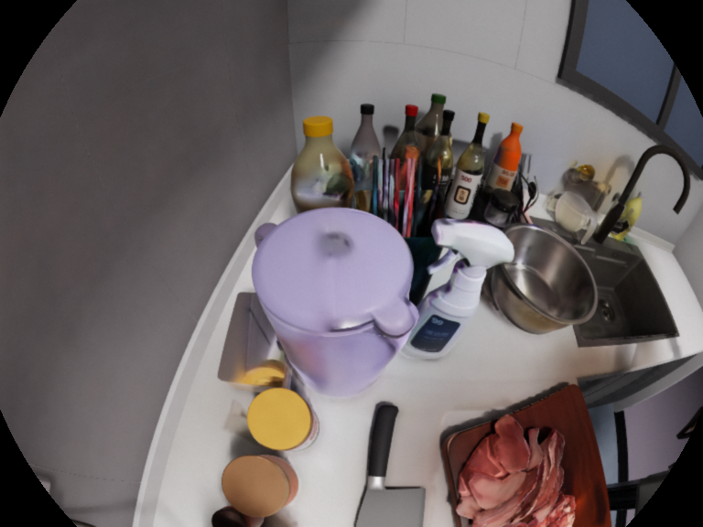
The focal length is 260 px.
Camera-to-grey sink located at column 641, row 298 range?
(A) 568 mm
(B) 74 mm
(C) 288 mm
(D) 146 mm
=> A
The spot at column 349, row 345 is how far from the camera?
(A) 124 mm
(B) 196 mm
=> B
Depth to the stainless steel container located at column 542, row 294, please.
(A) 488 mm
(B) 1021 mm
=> A
